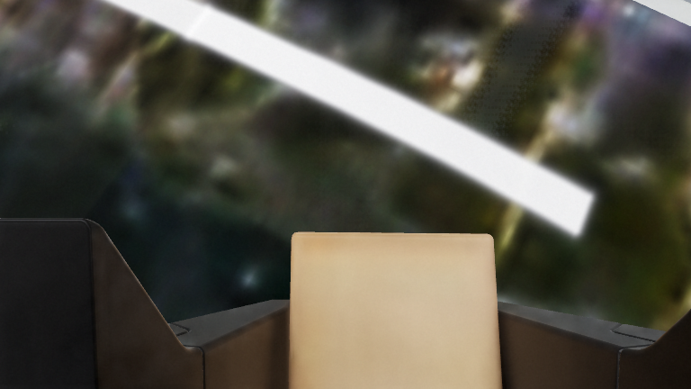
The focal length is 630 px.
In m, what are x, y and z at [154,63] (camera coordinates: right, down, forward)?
(-0.051, -0.035, 0.169)

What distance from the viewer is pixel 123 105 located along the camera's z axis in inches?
6.50

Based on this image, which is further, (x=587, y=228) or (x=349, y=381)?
(x=587, y=228)

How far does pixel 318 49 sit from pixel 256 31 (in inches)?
0.68

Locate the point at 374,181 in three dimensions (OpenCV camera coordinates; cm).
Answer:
(0.7, -0.3, 16.1)

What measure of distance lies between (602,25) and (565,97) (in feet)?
0.081

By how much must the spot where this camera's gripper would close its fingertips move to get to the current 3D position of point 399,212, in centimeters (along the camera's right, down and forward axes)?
(0.9, -2.0, 4.6)

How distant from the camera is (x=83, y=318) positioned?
0.134ft

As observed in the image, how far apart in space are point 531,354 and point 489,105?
98 mm

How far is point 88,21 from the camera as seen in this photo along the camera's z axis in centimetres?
17.2

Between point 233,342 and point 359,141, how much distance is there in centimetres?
9.9

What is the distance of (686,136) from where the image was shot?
165 mm

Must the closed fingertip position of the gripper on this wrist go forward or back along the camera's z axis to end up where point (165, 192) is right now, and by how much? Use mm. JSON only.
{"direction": "forward", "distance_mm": 46}

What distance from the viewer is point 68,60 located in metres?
0.168

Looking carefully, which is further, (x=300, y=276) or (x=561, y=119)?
(x=561, y=119)

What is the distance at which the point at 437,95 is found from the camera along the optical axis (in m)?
0.168

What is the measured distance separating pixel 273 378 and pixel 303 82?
97 mm

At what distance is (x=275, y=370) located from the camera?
0.295ft

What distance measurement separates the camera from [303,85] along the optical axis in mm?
168

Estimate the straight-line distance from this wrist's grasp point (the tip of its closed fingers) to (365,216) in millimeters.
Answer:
49

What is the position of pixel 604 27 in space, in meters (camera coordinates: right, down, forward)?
(0.071, -0.046, 0.174)

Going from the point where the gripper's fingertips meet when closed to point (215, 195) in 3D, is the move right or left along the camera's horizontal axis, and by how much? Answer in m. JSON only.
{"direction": "left", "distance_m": 0.037}

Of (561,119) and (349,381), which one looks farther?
(561,119)

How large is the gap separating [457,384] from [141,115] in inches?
4.43

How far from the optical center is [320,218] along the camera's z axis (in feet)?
0.517
